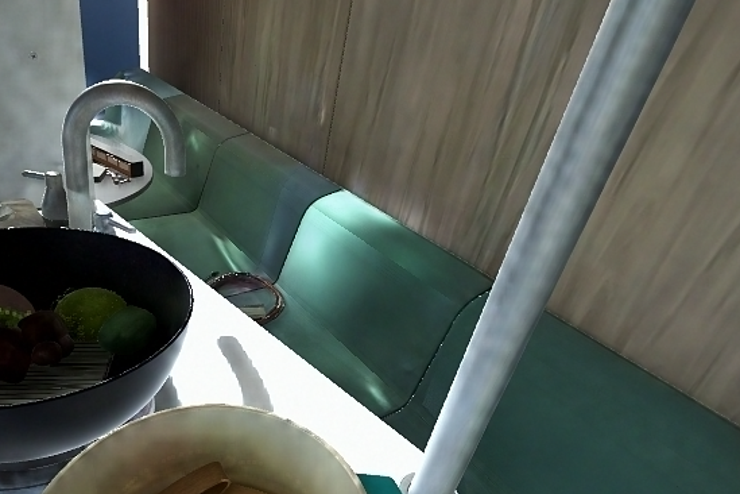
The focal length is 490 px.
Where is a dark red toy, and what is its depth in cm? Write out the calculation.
Location: (34, 339)
Edges: (3, 324), (10, 383)
Span in the image = sqrt((10 - 3)^2 + (383 - 324)^2) = 59 px
Actual span ≈ 3.2 cm
Depth = focal length * actual span / span in the image = 490 * 3.2 / 59 = 26.6 cm
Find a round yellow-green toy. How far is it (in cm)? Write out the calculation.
Location: (112, 312)
Edges: (95, 342), (111, 291)
Span in the image = sqrt((111 - 95)^2 + (342 - 291)^2) = 53 px
Actual span ≈ 3.4 cm
Depth = focal length * actual span / span in the image = 490 * 3.4 / 53 = 31.4 cm
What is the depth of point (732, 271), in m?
1.046
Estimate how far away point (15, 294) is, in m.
0.299
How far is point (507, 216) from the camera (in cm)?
144.3
